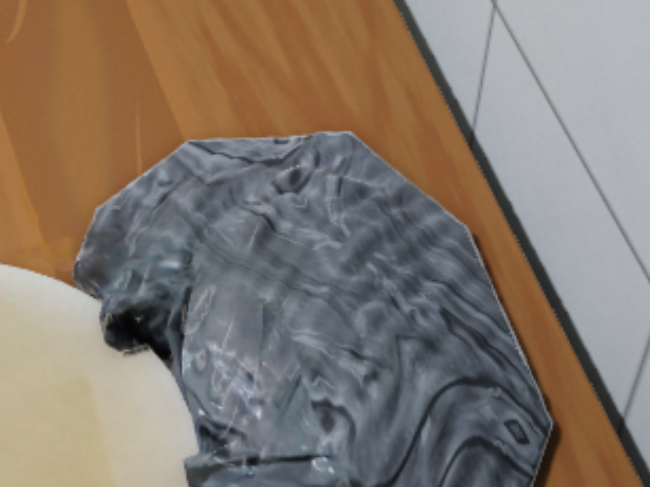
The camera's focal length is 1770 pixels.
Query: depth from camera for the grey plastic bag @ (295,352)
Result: 1.33 meters
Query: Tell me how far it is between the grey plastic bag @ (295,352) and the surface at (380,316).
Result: 0.07 meters
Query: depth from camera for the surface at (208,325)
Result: 1.37 meters
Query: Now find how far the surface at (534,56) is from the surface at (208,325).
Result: 0.34 meters
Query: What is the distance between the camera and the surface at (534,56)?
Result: 1.43 meters
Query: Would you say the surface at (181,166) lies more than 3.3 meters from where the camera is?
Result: no
